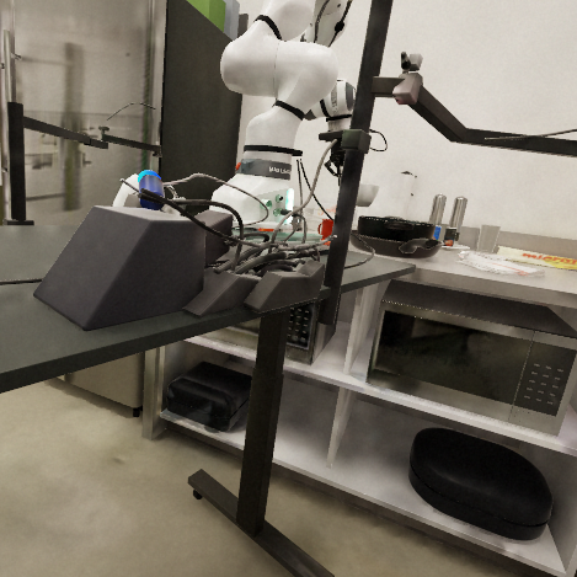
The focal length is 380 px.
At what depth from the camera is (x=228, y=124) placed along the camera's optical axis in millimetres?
1896

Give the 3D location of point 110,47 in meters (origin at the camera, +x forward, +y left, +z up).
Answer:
(1.344, 0.671, 0.905)

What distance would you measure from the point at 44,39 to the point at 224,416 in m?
1.681

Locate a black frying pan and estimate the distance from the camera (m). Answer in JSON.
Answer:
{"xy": [390, 250], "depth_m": 1.206}

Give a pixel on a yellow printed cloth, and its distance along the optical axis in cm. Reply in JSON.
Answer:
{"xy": [534, 260], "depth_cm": 153.7}

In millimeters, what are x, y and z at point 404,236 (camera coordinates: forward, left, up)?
(1211, -347, 160)

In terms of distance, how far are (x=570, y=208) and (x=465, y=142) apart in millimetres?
1350

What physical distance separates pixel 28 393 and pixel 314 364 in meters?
1.431

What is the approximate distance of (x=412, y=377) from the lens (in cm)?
122.4

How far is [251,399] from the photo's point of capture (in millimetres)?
1076

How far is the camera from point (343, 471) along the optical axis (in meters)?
1.411

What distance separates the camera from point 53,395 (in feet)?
5.799

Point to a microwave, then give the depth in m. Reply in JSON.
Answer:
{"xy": [439, 330], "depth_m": 1.172}

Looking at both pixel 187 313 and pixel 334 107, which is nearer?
pixel 187 313

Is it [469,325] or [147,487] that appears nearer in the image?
[469,325]

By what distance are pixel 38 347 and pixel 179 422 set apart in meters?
1.392

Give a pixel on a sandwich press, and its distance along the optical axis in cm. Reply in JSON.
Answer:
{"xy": [225, 397], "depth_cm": 148.9}

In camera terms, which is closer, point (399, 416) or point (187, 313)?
point (187, 313)

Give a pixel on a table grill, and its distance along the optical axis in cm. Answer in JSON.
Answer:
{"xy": [471, 493], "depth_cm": 124.6}

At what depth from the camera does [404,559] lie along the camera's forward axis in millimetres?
1272

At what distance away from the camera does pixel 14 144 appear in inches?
26.73

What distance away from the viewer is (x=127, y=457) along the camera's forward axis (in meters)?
1.470
